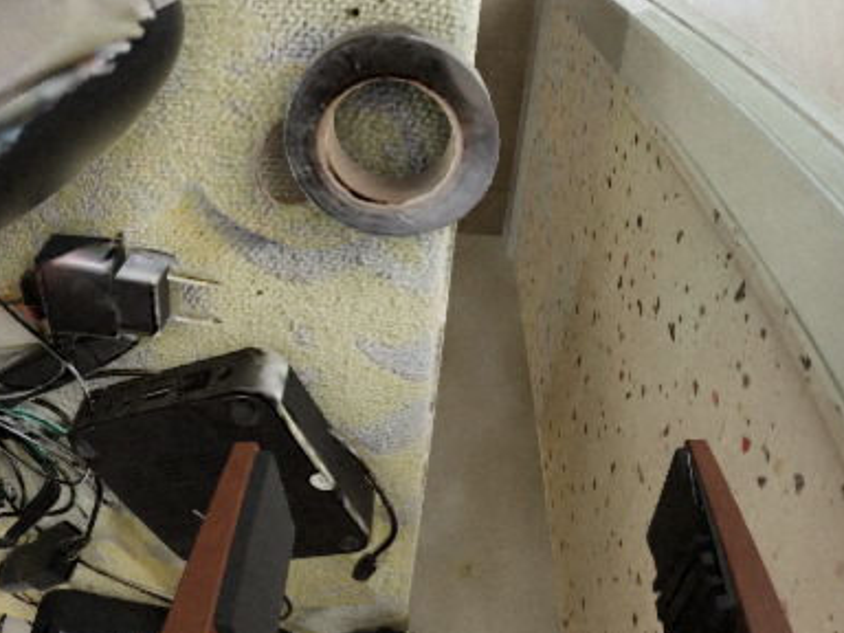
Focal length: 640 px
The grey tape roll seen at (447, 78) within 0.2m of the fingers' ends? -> Yes
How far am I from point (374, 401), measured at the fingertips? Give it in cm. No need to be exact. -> Approximately 18cm
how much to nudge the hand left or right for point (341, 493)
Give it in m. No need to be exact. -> Left 0.06m
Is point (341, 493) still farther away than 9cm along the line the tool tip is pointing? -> Yes
